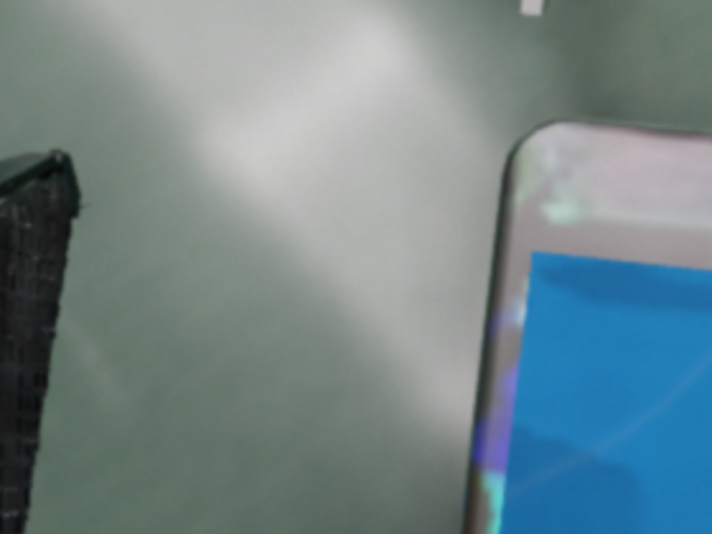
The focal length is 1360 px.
Tell me how far into the scene the spot at pixel (520, 512) sits, measured from the camera. Reply in plain English. The depth of the spot at pixel (520, 512) is 0.128 metres.
Work out how far the spot at pixel (662, 130) is from the camera's viewpoint. Reply in plain English. The camera depth at the spot at pixel (662, 130) is 0.127 metres.
Estimate the camera's range to the spot at pixel (555, 278). Reply in plain English. From the lens, the spot at pixel (555, 278) is about 0.127 metres away.
The spot at pixel (474, 458) to the spot at pixel (570, 423), how far? Reply in plain English. The estimated distance from the spot at pixel (570, 423) to the spot at pixel (474, 458) is 0.010 metres.
Give me the depth of the spot at pixel (474, 458). Reply in plain English. In this image, the depth of the spot at pixel (474, 458) is roughly 0.130 metres.
Give me the direct distance from the spot at pixel (555, 278) to the spot at pixel (662, 130). Reply in plain English. The distance separating the spot at pixel (555, 278) and the spot at pixel (662, 130) is roughly 0.017 metres.
